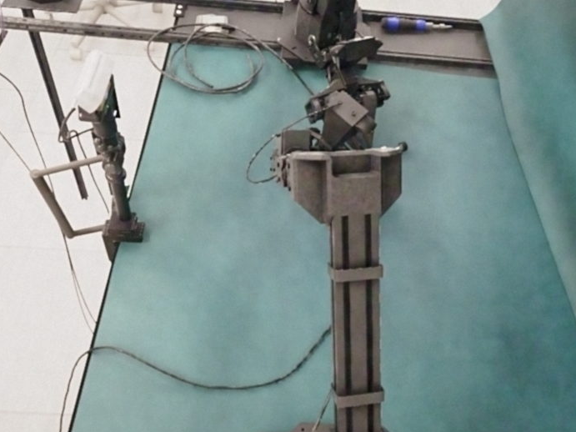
closer one? the screwdriver at <388, 22> / the surface at <303, 219>
Return JSON. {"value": "surface at <303, 219>"}
closer one? the surface at <288, 1> / the surface at <182, 205>
Return JSON. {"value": "surface at <182, 205>"}
closer one? the surface at <86, 87> / the coiled dark grey cable at <256, 48>
Return JSON. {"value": "surface at <86, 87>"}
closer one? the surface at <465, 177> / the surface at <382, 78>
Return JSON. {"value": "surface at <465, 177>"}
how far is it the coiled dark grey cable at <256, 48> to the screwdriver at <388, 22>
Give it in centimeters. Return JSON. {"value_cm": 32.8}
Based on this photo, what's the distance between the surface at <303, 219> and the surface at <182, 205>, in centimeters? Return JSON. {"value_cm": 20.0}
